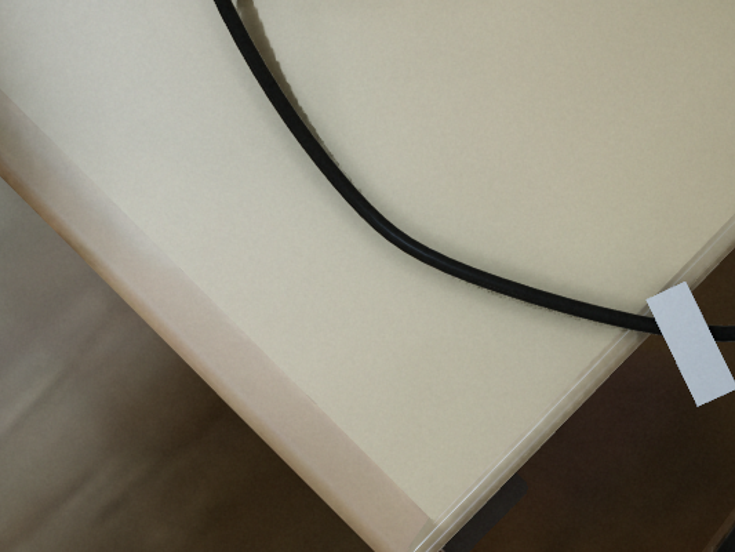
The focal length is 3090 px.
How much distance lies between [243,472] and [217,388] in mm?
766

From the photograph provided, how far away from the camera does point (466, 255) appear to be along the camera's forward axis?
1.313m

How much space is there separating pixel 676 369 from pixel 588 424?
7.0cm

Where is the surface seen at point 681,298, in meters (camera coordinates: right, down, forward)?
(0.132, 0.010, 1.300)

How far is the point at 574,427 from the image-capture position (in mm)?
2075

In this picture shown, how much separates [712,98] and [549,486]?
784mm

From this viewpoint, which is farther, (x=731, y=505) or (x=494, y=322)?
(x=731, y=505)

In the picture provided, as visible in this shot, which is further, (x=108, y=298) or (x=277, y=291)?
(x=108, y=298)

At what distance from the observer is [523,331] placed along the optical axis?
51.59 inches

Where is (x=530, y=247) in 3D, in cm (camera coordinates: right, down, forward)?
(6.9, -1.2, 131.3)

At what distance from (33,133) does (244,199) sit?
0.310 feet

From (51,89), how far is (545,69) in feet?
0.692

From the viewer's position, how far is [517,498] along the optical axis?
4.384 ft

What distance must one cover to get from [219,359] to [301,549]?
772 mm

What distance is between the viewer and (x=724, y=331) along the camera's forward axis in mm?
1305

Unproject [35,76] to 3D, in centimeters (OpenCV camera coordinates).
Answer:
(-14.2, -8.5, 131.9)

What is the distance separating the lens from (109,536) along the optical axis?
2.068 metres

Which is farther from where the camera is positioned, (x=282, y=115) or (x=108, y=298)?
(x=108, y=298)

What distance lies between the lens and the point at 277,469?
207.2 cm

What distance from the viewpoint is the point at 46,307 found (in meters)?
2.082

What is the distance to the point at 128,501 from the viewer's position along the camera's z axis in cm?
207.1
